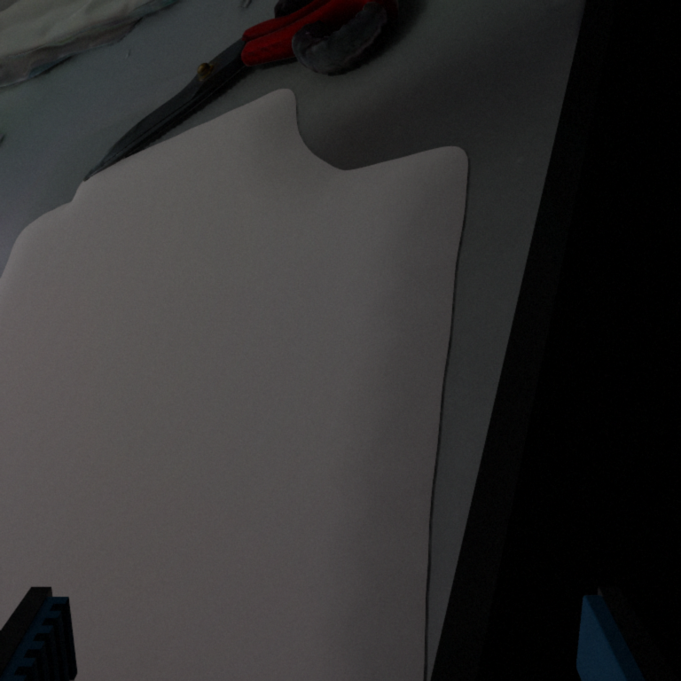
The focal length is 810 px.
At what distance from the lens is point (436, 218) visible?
1.243ft

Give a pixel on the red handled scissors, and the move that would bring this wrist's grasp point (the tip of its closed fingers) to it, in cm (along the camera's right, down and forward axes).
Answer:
(352, 27), offset (1.0, -23.8, 33.6)

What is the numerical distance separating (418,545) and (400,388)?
67 mm

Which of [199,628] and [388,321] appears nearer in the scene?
[199,628]

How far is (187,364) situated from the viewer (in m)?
0.420

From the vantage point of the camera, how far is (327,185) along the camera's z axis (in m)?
0.441

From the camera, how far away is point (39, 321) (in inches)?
21.09

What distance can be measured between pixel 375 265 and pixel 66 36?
1.876 feet

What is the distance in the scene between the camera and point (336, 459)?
33.0cm

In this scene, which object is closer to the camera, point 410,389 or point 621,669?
point 621,669

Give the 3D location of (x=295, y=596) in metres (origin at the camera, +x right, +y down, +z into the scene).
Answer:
(-0.017, 0.097, 0.307)

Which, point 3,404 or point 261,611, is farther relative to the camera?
point 3,404

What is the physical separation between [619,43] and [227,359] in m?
1.301

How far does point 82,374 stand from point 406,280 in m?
0.215

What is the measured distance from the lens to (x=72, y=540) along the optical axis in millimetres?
398

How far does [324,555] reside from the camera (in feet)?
1.014

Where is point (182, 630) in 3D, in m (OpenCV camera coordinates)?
(-0.064, 0.118, 0.329)

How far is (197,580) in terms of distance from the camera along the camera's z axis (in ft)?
1.111
